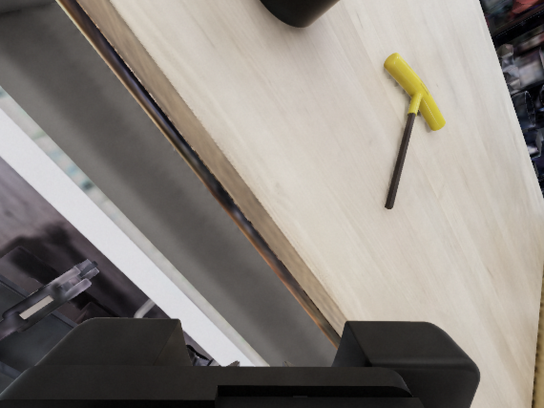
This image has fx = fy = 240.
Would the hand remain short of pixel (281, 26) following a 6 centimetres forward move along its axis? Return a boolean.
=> true
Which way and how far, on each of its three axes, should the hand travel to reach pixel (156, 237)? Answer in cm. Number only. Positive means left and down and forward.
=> (12.6, -2.0, 15.2)
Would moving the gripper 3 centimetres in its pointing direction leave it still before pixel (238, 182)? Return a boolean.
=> true
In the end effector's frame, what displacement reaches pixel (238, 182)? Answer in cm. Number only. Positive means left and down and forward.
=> (1.8, -9.8, 7.0)
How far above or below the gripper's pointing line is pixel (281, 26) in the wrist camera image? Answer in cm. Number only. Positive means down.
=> -22.4
